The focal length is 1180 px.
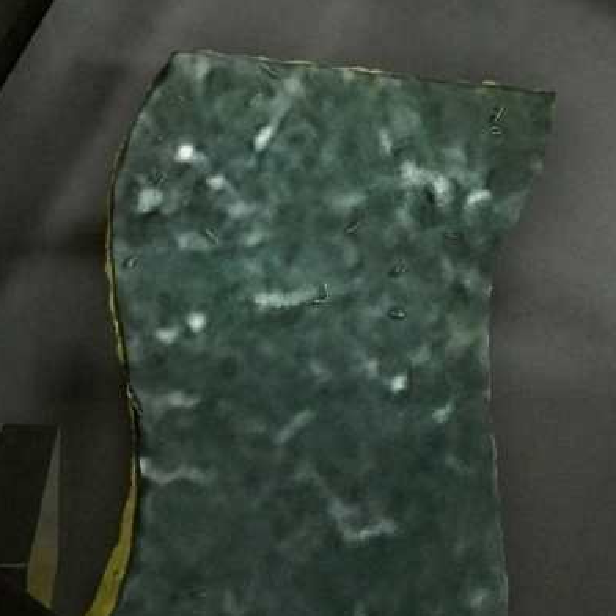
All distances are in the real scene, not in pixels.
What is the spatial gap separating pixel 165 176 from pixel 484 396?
0.203 feet

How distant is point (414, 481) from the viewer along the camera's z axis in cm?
19.2

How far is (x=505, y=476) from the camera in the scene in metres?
0.221

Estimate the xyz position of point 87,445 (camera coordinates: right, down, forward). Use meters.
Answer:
(-0.039, 0.025, 0.209)

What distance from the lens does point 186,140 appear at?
0.588ft

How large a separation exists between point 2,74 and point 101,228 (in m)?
0.032

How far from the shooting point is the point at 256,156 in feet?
0.595

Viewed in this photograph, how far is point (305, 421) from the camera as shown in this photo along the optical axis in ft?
0.616

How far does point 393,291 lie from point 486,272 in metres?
0.015

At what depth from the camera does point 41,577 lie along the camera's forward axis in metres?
0.138

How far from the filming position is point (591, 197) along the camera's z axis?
8.63 inches

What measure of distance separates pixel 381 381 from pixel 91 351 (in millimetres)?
54

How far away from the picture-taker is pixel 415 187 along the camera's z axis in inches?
7.31

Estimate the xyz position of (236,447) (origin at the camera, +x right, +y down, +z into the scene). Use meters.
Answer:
(-0.011, 0.022, 0.187)

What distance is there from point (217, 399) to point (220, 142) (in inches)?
1.59

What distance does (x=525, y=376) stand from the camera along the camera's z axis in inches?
8.66

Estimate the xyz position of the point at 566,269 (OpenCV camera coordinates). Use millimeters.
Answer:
(47, -7, 220)
